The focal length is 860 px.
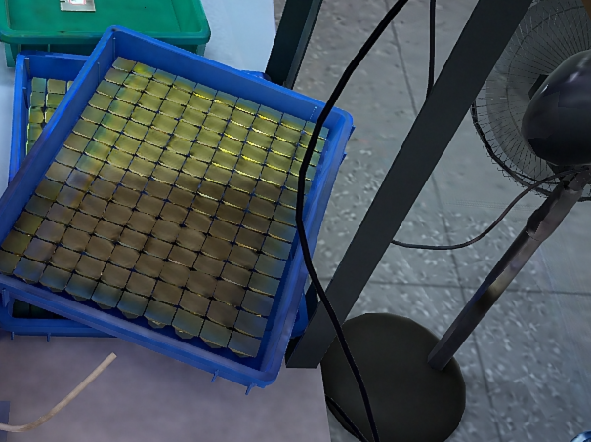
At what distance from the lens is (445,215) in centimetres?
226.4

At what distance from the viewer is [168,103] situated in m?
1.15

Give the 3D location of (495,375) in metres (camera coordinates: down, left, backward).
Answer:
(0.357, -0.463, -1.995)

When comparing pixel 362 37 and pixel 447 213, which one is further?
pixel 362 37

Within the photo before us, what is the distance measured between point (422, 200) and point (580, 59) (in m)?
0.98

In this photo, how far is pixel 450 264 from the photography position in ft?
7.10

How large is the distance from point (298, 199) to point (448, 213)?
1563 millimetres

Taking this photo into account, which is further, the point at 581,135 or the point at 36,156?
the point at 581,135

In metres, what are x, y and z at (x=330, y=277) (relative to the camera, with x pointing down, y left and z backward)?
(0.134, -0.083, -2.042)

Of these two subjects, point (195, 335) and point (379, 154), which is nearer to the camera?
point (195, 335)

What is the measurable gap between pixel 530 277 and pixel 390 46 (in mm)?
862

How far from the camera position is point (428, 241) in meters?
2.19

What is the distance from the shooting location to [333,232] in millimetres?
2128

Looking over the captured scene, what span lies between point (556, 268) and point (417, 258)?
1.278ft

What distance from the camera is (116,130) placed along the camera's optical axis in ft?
3.62

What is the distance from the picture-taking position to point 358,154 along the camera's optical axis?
231.7 cm

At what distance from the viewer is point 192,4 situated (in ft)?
4.19
